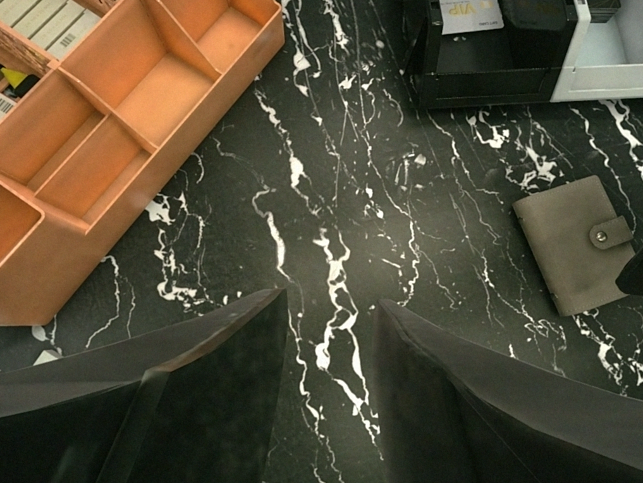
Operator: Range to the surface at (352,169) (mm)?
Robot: 358 millimetres
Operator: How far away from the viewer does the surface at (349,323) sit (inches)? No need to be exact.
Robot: 13 inches
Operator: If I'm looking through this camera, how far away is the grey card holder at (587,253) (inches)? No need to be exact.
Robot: 13 inches
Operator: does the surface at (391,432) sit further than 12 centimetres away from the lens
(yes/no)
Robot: no
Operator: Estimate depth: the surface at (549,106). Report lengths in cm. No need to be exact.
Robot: 38 centimetres
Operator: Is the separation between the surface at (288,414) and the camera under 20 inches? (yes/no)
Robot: yes
